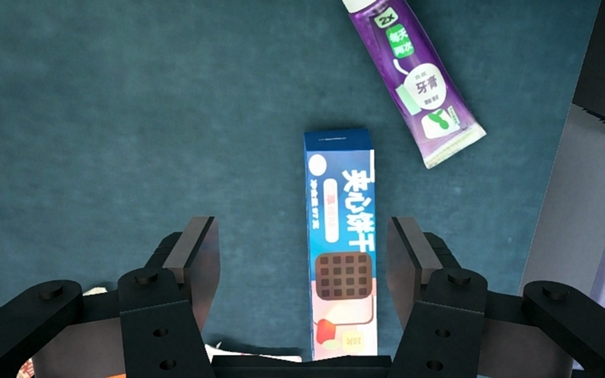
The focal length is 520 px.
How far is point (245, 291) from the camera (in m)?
0.458
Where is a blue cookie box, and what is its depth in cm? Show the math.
Position in the image: (354, 231)
Edge pixels: (307, 245), (375, 243)
Span in the image = √((375 - 307)² + (245 - 243)²) = 68 px
Physical span ≈ 5.3 cm
Depth = focal length × physical span / span in the image = 520 × 5.3 / 68 = 40.5 cm
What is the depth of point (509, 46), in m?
0.385
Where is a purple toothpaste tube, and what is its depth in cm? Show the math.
Position in the image: (407, 59)
Edge pixels: (389, 90), (441, 63)
Span in the image = √((441 - 389)² + (90 - 63)²) = 59 px
Physical span ≈ 4.1 cm
Depth = focal length × physical span / span in the image = 520 × 4.1 / 59 = 36.1 cm
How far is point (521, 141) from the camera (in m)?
0.414
